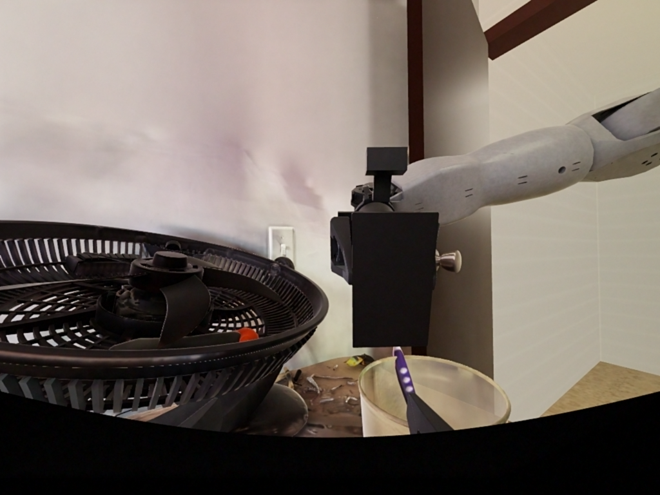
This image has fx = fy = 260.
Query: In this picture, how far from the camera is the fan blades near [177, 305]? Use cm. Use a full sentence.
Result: Measured from the camera, the fan blades near [177, 305] is 28.5cm away.
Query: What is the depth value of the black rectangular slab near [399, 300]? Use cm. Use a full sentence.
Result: In this image, the depth of the black rectangular slab near [399, 300] is roughly 23.1cm.
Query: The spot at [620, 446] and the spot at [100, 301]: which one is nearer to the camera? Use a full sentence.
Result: Of the spot at [620, 446] and the spot at [100, 301], the one in front from the camera's view is the spot at [620, 446].
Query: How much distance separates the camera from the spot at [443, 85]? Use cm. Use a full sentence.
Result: The spot at [443, 85] has a depth from the camera of 76.5cm.
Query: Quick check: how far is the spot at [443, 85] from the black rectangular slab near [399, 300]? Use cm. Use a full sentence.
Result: As the crow flies, the spot at [443, 85] to the black rectangular slab near [399, 300] is 79.5cm.
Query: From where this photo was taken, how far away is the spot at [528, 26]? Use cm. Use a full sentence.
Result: The z-distance from the camera to the spot at [528, 26] is 116.5cm.
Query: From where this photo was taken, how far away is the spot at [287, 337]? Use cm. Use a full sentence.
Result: Along the camera's viewing axis, the spot at [287, 337] is 24.0cm out.
